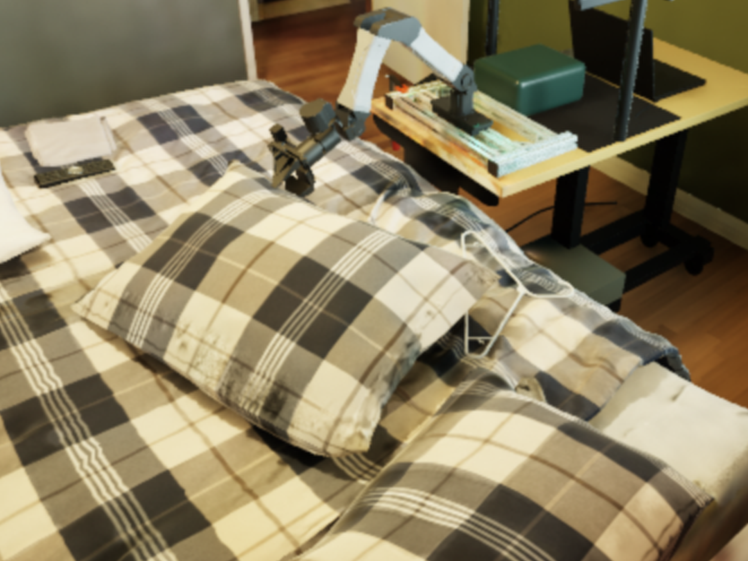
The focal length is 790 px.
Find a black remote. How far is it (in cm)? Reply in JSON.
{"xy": [90, 169], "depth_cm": 206.4}
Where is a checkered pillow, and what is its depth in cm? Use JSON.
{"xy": [323, 345], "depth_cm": 133.6}
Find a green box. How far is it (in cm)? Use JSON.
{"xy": [501, 76], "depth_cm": 220.4}
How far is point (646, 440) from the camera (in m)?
1.398
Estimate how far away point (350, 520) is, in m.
1.125
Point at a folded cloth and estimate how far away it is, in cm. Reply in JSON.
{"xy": [65, 147], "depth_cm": 211.4}
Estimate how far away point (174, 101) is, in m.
2.395
